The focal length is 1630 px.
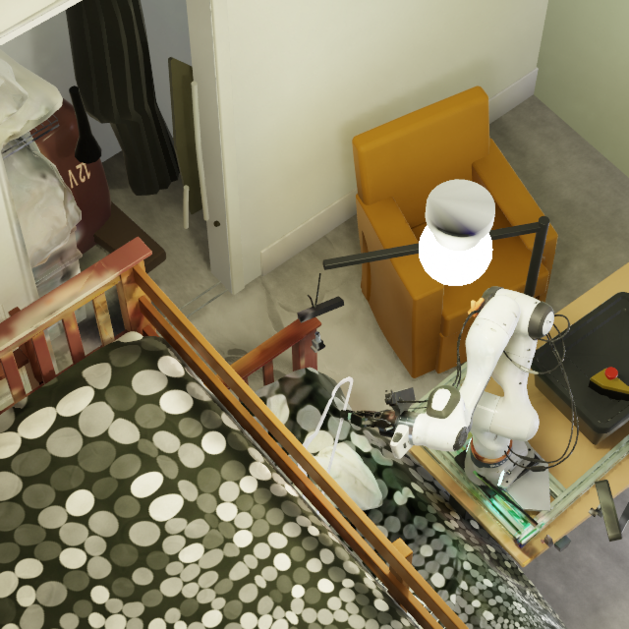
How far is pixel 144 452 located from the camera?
409.8 cm

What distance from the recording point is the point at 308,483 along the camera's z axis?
4.069 meters

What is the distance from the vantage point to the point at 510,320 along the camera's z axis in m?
4.479

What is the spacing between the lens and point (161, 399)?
418.1 cm

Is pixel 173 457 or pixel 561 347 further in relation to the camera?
pixel 561 347

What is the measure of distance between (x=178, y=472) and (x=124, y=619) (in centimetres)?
40.4

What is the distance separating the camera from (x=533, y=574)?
570.1 cm

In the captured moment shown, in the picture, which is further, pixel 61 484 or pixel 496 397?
pixel 496 397

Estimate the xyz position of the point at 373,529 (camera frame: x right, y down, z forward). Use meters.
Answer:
(0.140, 0.506, 3.835)

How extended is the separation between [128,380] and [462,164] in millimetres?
2067

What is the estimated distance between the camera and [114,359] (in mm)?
4275

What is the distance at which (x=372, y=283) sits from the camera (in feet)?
20.043

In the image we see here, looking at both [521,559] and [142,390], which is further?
[521,559]

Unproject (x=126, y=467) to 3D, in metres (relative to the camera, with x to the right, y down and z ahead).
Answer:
(-0.472, 0.383, 4.077)

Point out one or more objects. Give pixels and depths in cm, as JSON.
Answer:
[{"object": "white clothes hanger", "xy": [327, 406], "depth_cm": 442.8}]

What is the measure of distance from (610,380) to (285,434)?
1395mm

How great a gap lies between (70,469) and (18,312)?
42.2cm

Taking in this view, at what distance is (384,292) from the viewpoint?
594.0cm
